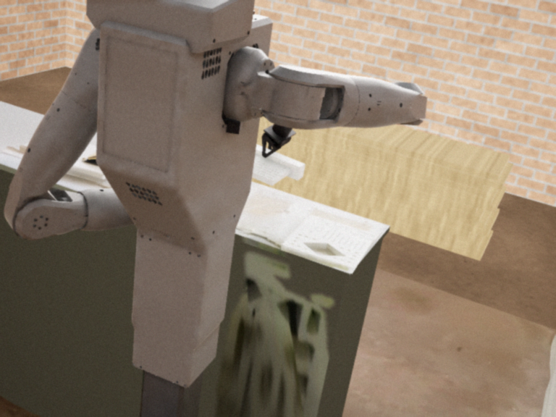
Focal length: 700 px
1. How far off is the white plaque at 345,237 from whoever took this picture?
1. 12.45 m 2. 6.90 m 3. 3.82 m 4. 2.12 m
4
2. How far from the camera would you say the point at 280,117 is?
1. 2.05 m 2. 3.02 m 3. 1.39 m 4. 0.95 m
3
3. How far back from the lens is the point at 266,98?
1. 1.40 m 2. 2.24 m
1
4. From the viewpoint of this shot, is the point at 204,27 under 3 m away?
1. No 2. Yes
2
5. Now find how far the point at 266,98 is from the point at 280,117.
1. 0.18 m 2. 0.05 m 3. 0.09 m 4. 0.35 m
2
6. Compute the depth of the point at 145,125 in camera coordinates.
1. 0.36 m 2. 1.31 m 3. 0.69 m
2
7. From the camera's point of view, is the point at 221,72 more than 0.6 m away?
1. No 2. Yes
2
